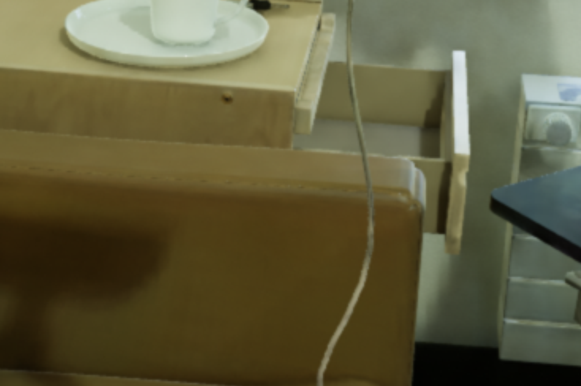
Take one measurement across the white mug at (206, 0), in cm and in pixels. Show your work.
Physical span ~ 12.3 cm
Edges: (150, 0), (248, 0)
Span in pixels = 248 - 150 = 98 px
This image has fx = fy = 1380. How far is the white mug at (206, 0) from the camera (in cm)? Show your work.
Depth = focal length * physical span / span in pixels = 1380 * 12.3 / 98 = 173.2 cm
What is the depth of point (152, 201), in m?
1.50
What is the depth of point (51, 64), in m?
1.69
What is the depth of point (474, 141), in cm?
218.3
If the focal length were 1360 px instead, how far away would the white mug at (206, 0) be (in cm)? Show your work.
Depth = focal length * physical span / span in pixels = 1360 * 12.3 / 98 = 170.7 cm
